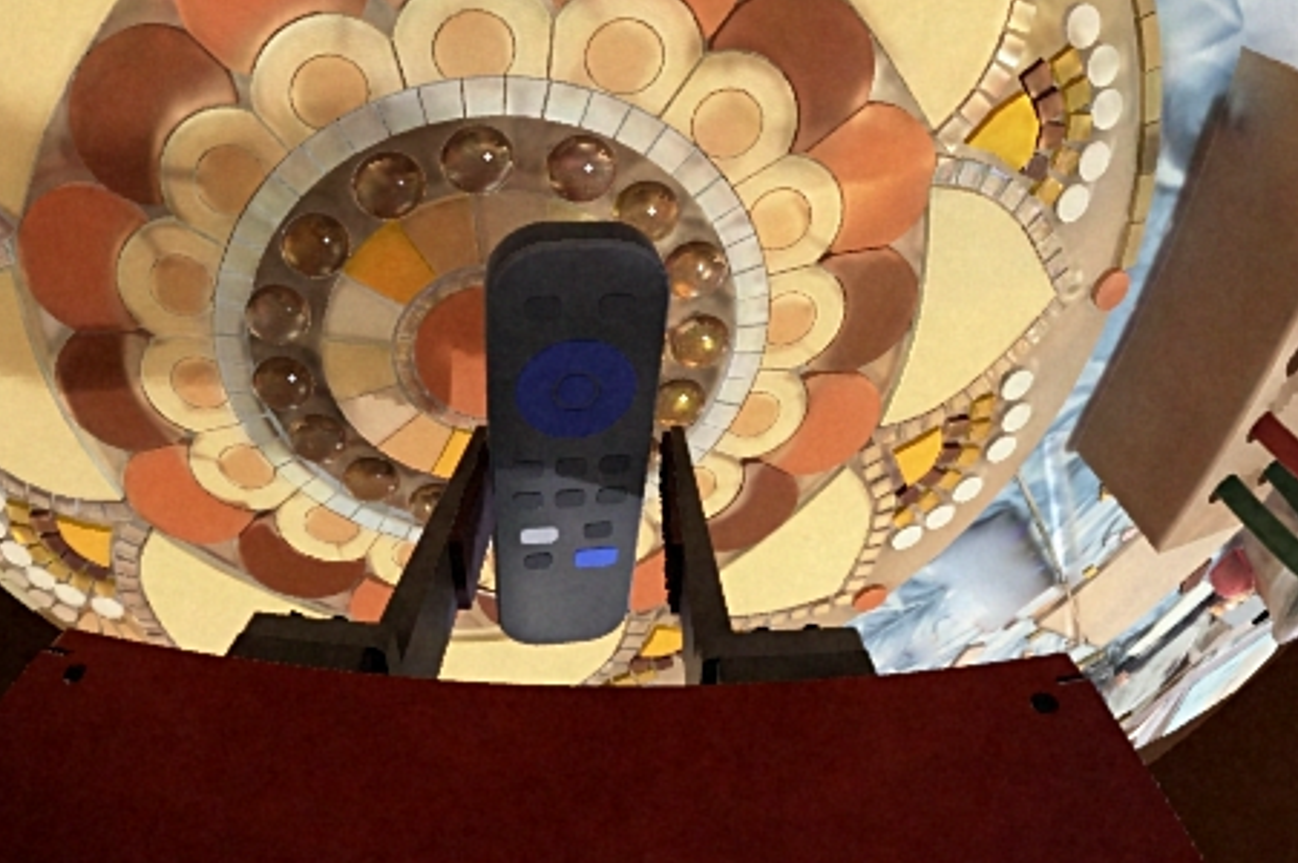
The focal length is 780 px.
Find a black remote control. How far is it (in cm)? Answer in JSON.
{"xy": [579, 455], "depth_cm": 19.1}
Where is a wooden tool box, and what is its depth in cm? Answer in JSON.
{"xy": [1270, 159], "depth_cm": 22.5}
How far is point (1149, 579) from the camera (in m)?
0.46
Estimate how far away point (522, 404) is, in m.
0.18
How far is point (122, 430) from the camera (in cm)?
21.7
